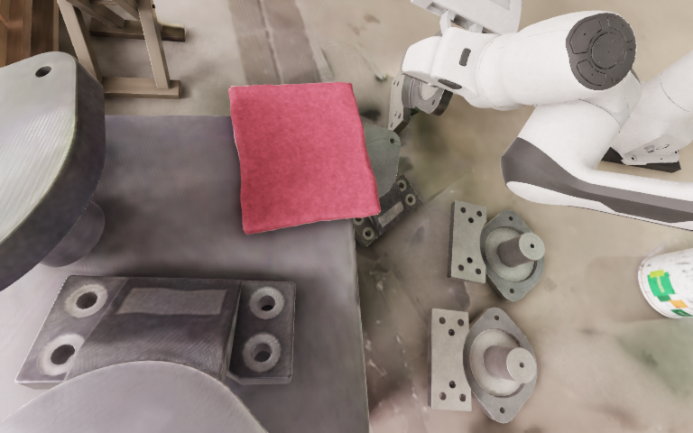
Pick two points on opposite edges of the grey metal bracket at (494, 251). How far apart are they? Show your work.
Real size ≈ 14.7 cm
Opposite edges: (488, 284), (502, 212)
Size in pixels = √((502 − 488)² + (284 − 212)²) = 73 px
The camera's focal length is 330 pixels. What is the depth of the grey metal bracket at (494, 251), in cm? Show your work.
Depth = focal length × real size / size in pixels = 330 × 14.7 / 73 = 66.5 cm
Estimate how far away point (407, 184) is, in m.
0.625
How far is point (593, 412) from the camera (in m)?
0.575
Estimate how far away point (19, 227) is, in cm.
14.1
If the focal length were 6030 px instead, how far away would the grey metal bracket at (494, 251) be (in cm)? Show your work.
Depth = focal length × real size / size in pixels = 6030 × 14.7 / 73 = 1214.3 cm
